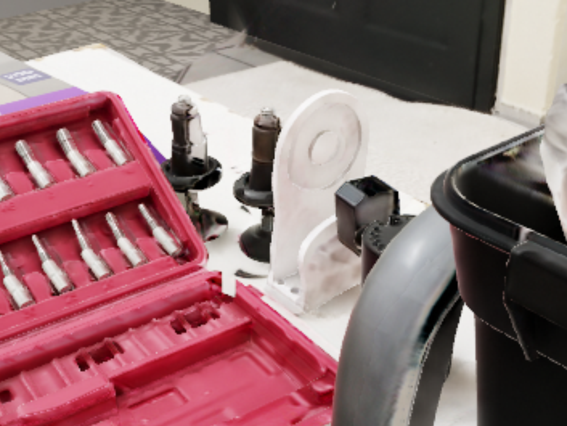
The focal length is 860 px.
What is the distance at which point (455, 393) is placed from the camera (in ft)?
1.28

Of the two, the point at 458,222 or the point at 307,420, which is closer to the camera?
the point at 458,222

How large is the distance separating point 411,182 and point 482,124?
359mm

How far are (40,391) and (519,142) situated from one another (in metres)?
0.23

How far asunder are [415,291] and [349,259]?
17.4 cm

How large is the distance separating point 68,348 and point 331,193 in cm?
16.1

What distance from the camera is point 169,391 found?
1.263 feet

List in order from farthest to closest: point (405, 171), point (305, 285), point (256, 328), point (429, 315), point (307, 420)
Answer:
point (405, 171)
point (305, 285)
point (256, 328)
point (307, 420)
point (429, 315)

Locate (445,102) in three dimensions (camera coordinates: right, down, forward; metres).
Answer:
(0.397, -0.272, 2.127)

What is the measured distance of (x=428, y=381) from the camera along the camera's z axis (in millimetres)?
316

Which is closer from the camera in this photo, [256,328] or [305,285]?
[256,328]

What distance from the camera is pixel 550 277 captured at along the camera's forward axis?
8.04 inches

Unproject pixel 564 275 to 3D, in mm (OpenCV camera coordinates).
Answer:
(65, 14, 201)

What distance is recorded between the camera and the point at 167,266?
1.446 ft

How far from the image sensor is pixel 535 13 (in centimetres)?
190.3

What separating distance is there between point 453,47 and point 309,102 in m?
1.71

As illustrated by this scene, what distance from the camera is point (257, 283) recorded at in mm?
468

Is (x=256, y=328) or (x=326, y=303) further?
(x=326, y=303)

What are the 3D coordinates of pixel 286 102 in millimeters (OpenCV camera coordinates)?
(7, -276, 2140)

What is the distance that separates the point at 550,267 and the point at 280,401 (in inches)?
7.28

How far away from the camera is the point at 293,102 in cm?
213.9

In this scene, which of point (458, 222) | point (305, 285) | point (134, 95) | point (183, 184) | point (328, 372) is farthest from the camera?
point (134, 95)

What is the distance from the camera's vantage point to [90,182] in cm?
45.7
